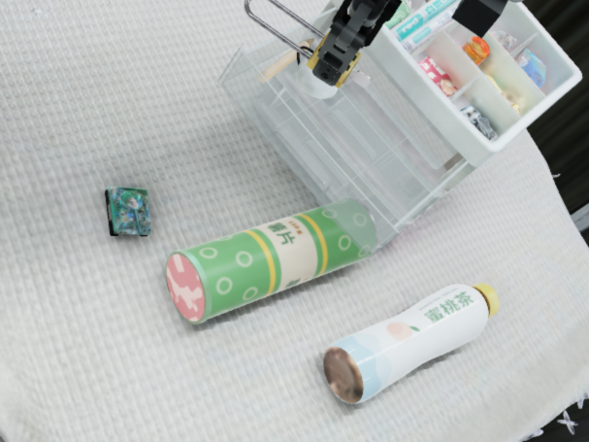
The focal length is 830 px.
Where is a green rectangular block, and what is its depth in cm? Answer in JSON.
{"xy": [122, 204], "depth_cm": 76.1}
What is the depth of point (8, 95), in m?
0.78
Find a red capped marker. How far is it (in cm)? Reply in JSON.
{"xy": [428, 9], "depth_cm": 80.3}
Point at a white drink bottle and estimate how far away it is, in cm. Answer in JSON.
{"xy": [365, 370], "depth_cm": 76.6}
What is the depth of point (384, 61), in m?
0.78
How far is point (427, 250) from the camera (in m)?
0.96
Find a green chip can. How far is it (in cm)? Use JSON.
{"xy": [237, 260], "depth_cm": 74.2}
